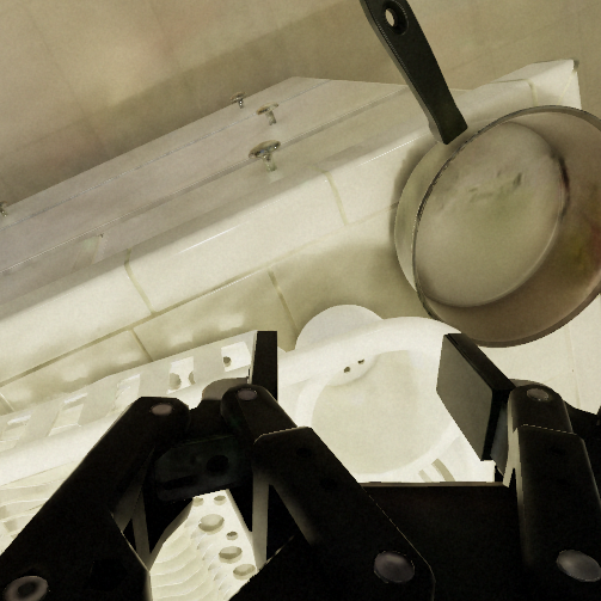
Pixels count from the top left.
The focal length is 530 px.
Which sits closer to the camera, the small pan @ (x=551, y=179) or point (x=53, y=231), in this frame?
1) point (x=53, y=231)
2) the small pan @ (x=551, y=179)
2

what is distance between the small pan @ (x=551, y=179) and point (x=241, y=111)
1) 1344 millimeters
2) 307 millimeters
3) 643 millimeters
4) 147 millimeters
3

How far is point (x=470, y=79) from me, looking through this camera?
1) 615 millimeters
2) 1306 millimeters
2

